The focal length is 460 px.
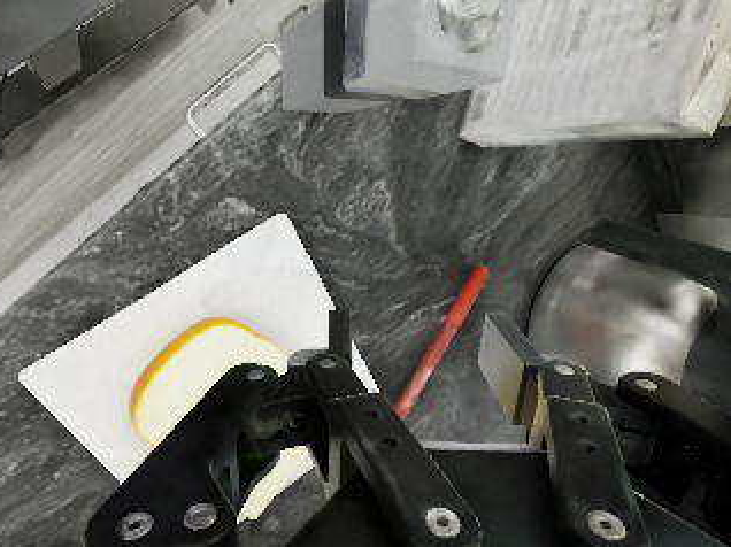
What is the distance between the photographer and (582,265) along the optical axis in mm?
430

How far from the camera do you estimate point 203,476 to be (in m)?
0.080

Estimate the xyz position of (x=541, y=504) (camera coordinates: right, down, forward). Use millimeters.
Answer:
(31, 42, 83)

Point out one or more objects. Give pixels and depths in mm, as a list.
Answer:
- red marker (470, 295): 397 mm
- white carton (635, 44): 261 mm

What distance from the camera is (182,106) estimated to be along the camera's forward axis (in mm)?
1041

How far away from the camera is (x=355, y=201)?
340 mm

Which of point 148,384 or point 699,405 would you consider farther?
point 148,384

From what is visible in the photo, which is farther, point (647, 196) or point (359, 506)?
point (647, 196)

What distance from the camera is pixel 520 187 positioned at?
41.5cm

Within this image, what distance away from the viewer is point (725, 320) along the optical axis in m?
0.336

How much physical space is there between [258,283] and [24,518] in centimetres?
21.2

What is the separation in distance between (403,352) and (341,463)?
0.976 ft

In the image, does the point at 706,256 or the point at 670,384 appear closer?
the point at 670,384

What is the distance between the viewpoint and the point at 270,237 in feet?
0.977

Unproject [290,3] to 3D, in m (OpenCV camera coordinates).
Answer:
(-0.185, -0.637, 1.113)

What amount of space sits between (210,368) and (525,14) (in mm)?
320

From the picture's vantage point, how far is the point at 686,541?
78 mm

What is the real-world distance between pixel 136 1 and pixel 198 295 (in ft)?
2.868
